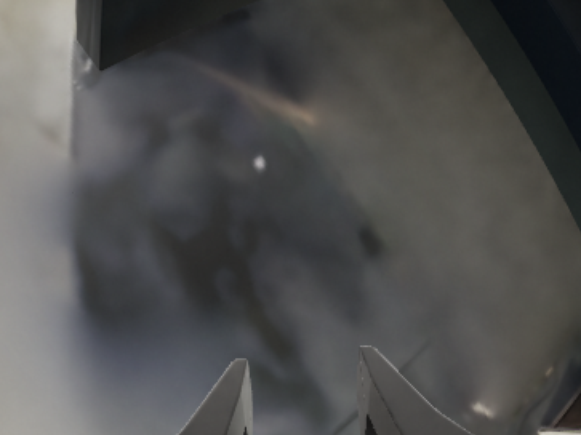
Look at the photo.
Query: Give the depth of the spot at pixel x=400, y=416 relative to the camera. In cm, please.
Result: 7.4
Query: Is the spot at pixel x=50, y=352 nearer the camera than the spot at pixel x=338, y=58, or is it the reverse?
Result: spot at pixel x=50, y=352
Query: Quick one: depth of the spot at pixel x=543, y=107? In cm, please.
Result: 120.2
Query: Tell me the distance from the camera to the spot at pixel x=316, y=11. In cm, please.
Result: 112.8
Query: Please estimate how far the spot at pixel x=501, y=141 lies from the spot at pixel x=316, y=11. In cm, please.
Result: 56.4
